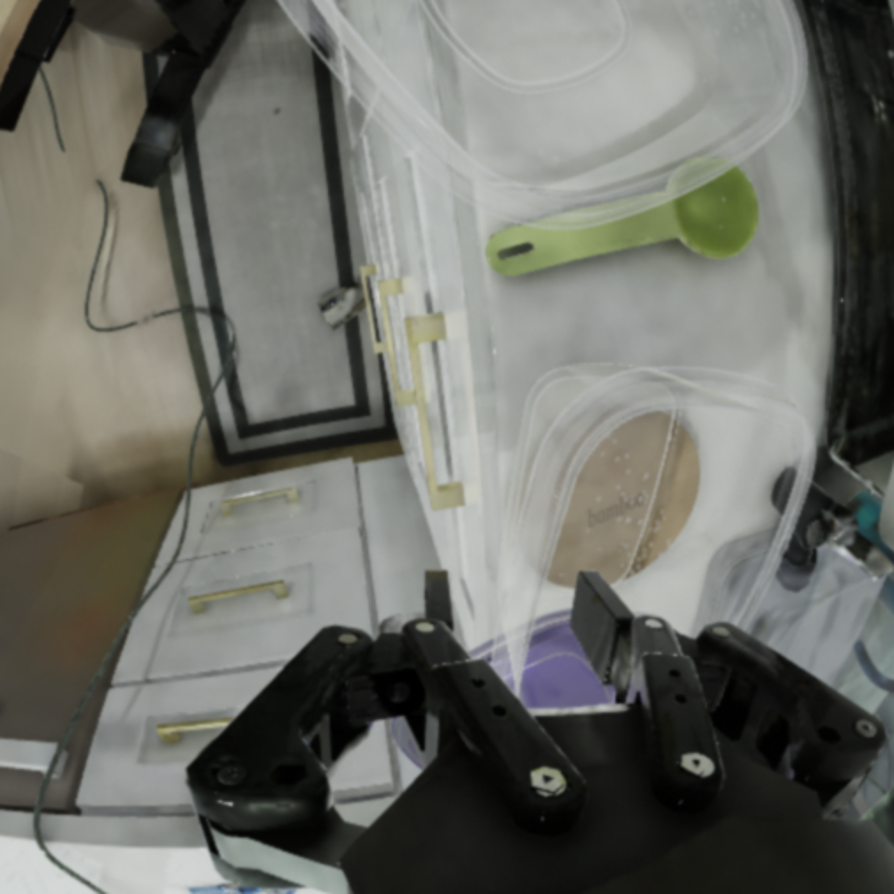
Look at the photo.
Question for the scene: gripper goes 0.1 m ahead in its facing direction — is point (603, 307) still beyond it? True or false?
False.

Align with point (436, 372): left or right? Use a full sentence.
Relative to my fingers, point (436, 372) is on my left.

how far to point (716, 307) from the fingertips
In m, please. Use a full sentence.
Measured at the fingertips, my distance to point (716, 307) is 0.162 m.

How much reach is still needed along the approach axis to get level with point (436, 372)? In m, please. Use a full sentence.
In the pointing direction, the distance still to close between the jaws and point (436, 372) is 0.246 m.

Lining up with point (603, 307) — what's the left/right and up/down move for the gripper? In m, please. Use a full sentence.
Along its own axes, the gripper should go toward point (603, 307) by 0.045 m right and 0.101 m up.

